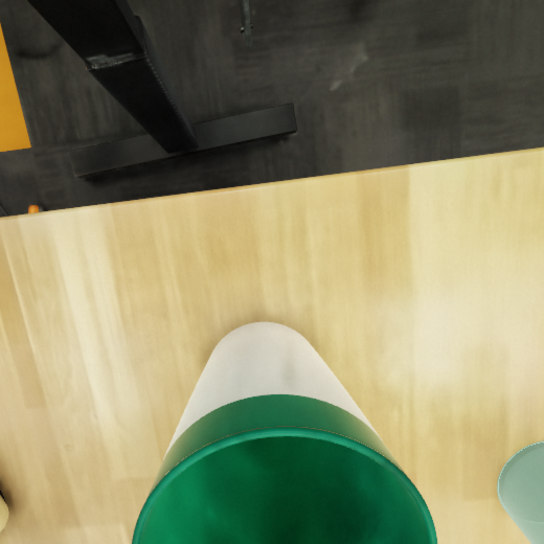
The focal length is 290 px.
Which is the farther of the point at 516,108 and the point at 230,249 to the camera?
the point at 516,108

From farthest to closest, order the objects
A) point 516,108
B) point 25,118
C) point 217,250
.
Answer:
point 516,108 > point 25,118 > point 217,250

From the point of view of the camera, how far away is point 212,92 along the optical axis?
81.4cm

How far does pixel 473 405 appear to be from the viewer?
7.05 inches

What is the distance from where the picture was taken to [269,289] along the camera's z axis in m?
0.161

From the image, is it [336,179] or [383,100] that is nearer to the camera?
[336,179]

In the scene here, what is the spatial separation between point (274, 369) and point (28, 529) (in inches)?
8.64

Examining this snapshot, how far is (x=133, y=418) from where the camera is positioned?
163 millimetres

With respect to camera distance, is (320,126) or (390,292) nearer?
(390,292)

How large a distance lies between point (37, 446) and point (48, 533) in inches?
2.49

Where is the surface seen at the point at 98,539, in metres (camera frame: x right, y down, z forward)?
(-0.113, 0.174, 0.171)

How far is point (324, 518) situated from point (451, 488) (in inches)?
4.95

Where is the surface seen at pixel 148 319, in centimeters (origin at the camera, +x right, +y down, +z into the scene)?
(-7.0, 2.7, 15.7)

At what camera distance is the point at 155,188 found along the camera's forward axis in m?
0.830

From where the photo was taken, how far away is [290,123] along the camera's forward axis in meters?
0.798

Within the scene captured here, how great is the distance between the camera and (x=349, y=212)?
0.522 ft

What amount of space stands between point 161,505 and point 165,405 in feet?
0.288

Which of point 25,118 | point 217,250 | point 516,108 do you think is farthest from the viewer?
point 516,108

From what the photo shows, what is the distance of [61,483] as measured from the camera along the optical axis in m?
0.164

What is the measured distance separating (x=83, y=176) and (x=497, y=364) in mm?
934

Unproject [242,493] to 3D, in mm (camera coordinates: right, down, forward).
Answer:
(-13, 97, 121)

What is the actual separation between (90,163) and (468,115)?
1.037 m

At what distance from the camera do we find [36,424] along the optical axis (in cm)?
15.9
